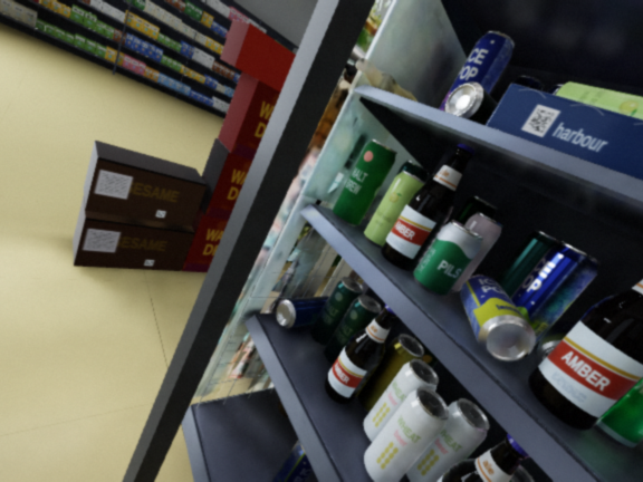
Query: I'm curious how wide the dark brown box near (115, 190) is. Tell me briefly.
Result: About 29.2cm across.
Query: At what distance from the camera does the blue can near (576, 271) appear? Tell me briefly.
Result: Around 42.3cm.
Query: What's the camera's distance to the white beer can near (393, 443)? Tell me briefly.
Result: Roughly 47.8cm.
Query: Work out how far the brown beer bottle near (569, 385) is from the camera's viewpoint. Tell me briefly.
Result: Maybe 32.7cm.
